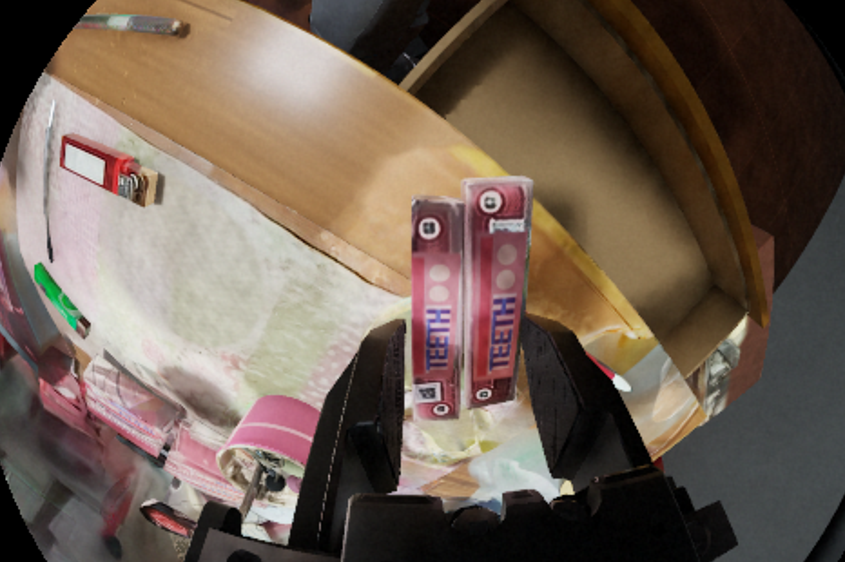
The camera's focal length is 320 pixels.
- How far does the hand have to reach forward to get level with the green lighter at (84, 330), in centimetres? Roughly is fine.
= 2
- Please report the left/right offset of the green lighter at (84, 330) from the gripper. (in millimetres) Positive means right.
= -266
